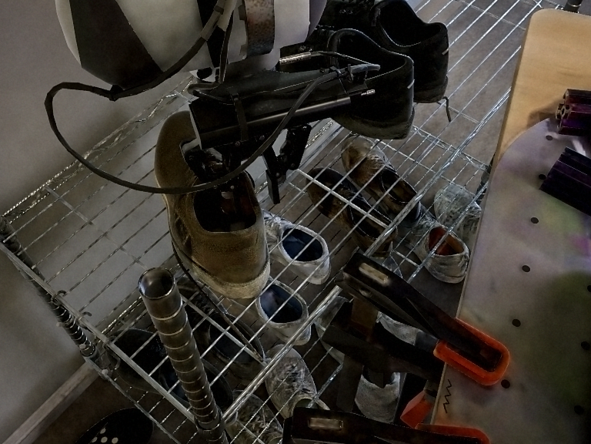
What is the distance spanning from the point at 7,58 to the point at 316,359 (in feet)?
2.786

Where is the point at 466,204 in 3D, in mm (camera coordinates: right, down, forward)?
(415, -42, 1385)

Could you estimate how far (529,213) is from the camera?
395mm

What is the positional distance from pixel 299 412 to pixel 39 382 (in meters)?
0.929

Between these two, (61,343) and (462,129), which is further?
(462,129)

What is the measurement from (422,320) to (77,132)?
0.637m

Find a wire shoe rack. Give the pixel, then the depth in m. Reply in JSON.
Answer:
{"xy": [151, 288], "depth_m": 0.364}

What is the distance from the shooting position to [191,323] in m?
1.041

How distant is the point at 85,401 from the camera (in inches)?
46.12

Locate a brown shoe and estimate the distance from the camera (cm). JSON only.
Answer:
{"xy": [214, 250], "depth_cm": 62.0}

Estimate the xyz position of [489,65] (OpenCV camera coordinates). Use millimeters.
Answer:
(604, -485, 1778)

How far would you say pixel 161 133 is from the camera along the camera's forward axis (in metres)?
0.750

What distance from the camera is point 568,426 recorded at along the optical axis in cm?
31.5

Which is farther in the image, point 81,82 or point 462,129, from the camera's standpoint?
point 462,129

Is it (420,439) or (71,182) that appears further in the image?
(71,182)

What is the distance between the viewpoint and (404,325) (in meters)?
1.187

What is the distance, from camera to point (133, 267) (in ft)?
3.652

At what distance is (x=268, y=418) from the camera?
108.7 cm

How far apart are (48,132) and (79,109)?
0.176 ft
